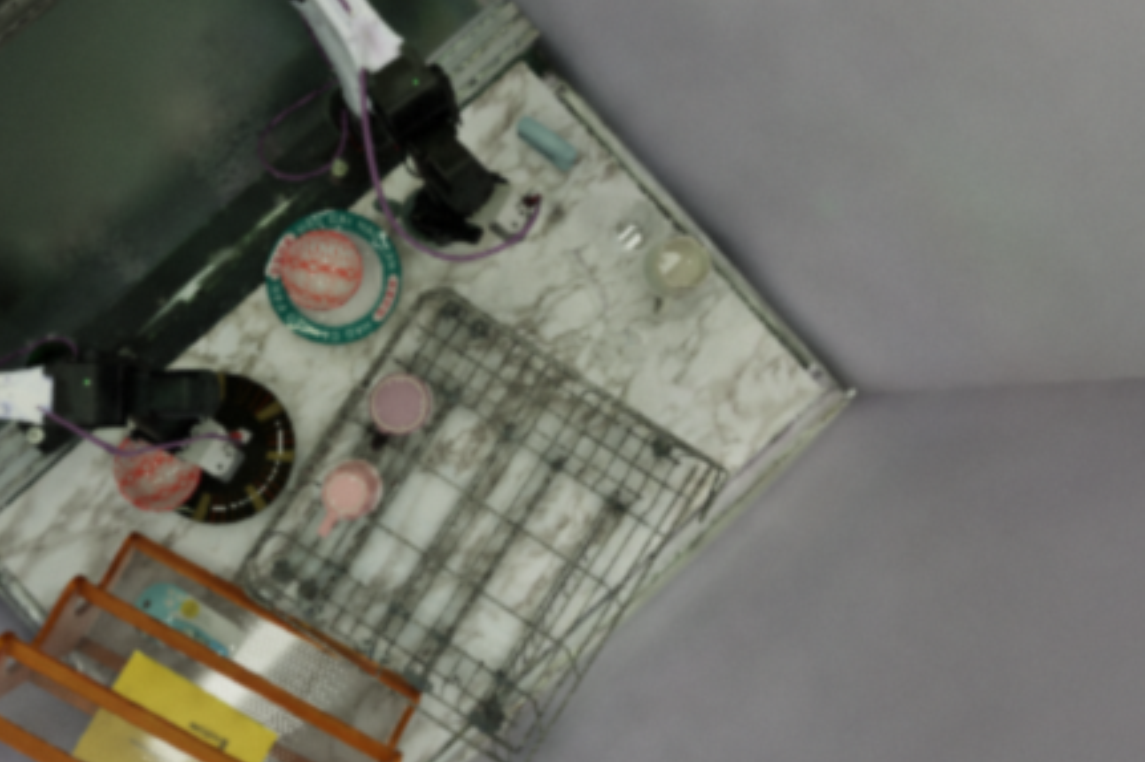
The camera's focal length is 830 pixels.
Would the red patterned bowl seen at (x=309, y=264) make it through a 0.2 m-wide passage? True or false?
Answer: True.
i need the depth for the red patterned bowl seen at (x=309, y=264)
[m]
Answer: About 1.26 m.
From where this photo was taken, how far away is the purple mug seen at (x=402, y=394) (m)?
Answer: About 1.16 m.
